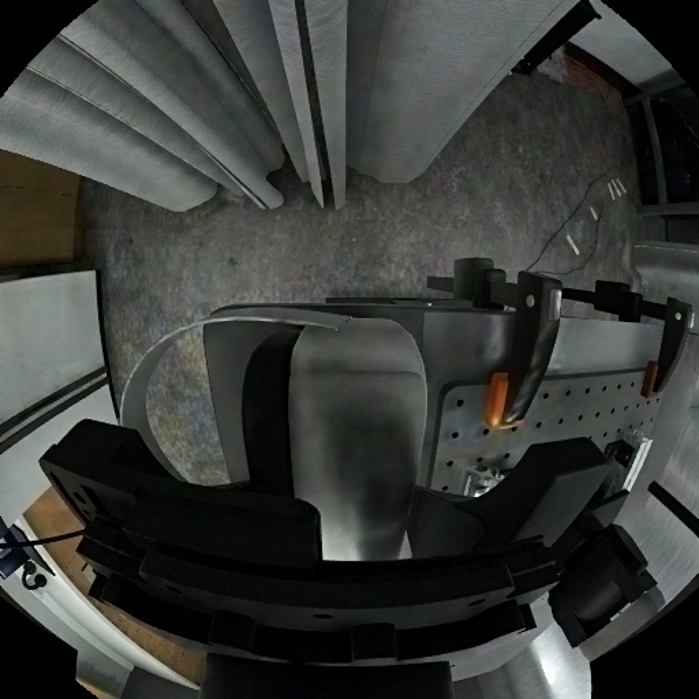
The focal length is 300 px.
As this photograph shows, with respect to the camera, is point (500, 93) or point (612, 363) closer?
point (612, 363)

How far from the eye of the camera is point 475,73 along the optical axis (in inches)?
11.75

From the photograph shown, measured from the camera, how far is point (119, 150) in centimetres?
48.9

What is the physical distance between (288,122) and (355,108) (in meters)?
0.164

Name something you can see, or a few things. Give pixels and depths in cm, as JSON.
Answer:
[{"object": "headset", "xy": [350, 445], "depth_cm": 10.4}]

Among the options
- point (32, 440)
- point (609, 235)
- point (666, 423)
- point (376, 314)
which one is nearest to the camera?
point (376, 314)

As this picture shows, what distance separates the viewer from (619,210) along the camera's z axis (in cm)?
104.5

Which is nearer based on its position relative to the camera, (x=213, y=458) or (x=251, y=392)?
(x=251, y=392)

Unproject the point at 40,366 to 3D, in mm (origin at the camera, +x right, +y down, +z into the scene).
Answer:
(-1198, 66, 695)

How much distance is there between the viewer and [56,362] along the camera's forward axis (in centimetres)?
78.9

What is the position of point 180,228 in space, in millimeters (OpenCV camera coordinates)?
(-728, -522, 1062)

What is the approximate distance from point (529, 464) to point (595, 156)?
1.932 m

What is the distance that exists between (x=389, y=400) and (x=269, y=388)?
4.5 cm

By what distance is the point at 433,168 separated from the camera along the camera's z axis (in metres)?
1.028

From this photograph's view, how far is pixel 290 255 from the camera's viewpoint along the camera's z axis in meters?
1.115

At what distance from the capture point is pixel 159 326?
1.171 meters

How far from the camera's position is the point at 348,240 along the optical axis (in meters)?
1.106

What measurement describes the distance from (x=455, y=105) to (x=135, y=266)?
4.538 ft
